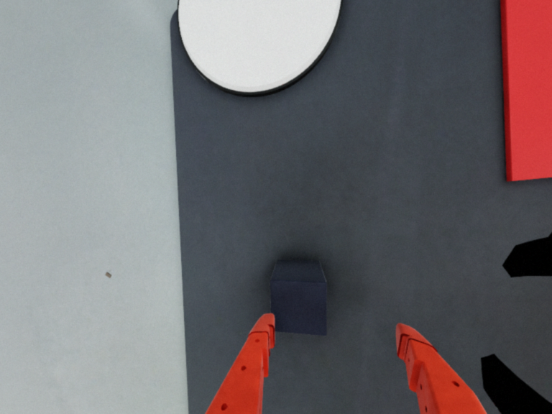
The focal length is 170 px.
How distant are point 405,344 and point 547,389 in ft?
0.430

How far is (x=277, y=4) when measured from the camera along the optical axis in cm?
10.4

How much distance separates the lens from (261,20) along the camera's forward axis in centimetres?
10.5

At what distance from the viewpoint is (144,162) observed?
0.131 metres

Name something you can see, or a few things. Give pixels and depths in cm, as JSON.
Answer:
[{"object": "dark cube", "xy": [291, 306], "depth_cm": 8.9}]

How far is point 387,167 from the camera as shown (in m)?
0.106

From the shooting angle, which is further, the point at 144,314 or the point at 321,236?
the point at 144,314

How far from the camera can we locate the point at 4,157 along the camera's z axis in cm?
14.9

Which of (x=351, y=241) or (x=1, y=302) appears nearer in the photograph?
(x=351, y=241)

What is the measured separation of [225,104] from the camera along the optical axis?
0.117 m

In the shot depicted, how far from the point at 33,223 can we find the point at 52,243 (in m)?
0.025

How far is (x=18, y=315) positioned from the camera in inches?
6.21

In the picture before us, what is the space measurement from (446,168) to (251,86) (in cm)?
13.1

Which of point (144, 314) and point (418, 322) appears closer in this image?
point (418, 322)

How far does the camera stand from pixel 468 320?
4.16 inches

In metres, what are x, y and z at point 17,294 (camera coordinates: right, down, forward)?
(-0.240, 0.081, 0.156)

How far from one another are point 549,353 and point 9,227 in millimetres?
414

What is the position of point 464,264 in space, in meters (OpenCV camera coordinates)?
(0.117, 0.036, 0.104)
